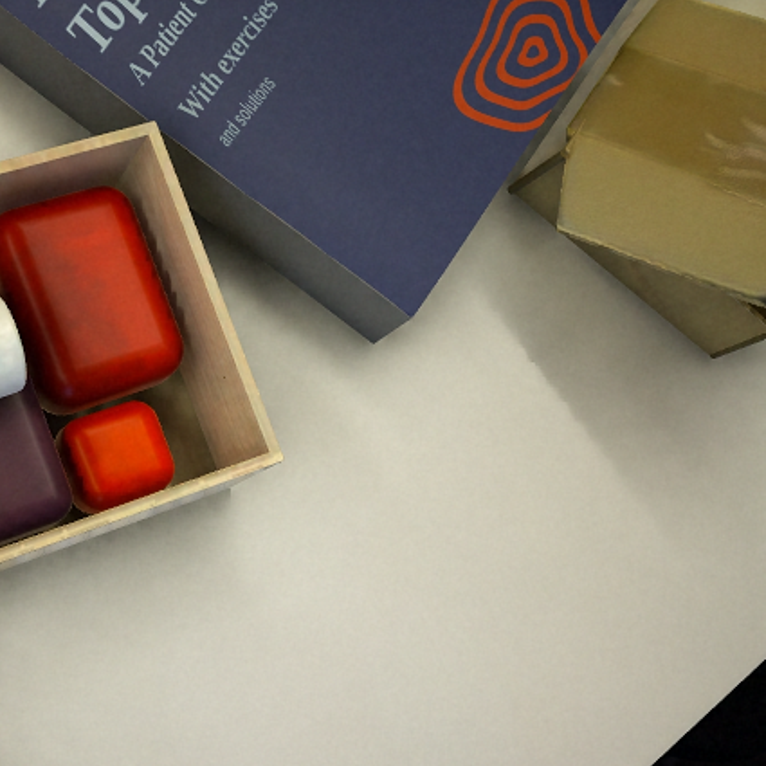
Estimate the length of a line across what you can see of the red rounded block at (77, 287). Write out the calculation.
Real size ≈ 7.6 cm
Endpoints: (45, 200), (119, 397)
Size in pixels = sqrt((119 - 45)^2 + (397 - 200)^2) = 210 px
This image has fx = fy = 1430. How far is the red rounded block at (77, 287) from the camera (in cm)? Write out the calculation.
Depth = focal length * real size / size in pixels = 1430 * 7.6 / 210 = 51.8 cm
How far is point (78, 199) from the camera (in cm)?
52.1
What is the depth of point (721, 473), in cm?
62.0
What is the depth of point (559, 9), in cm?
58.8
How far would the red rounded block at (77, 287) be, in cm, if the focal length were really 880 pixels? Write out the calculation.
Depth = focal length * real size / size in pixels = 880 * 7.6 / 210 = 31.8 cm
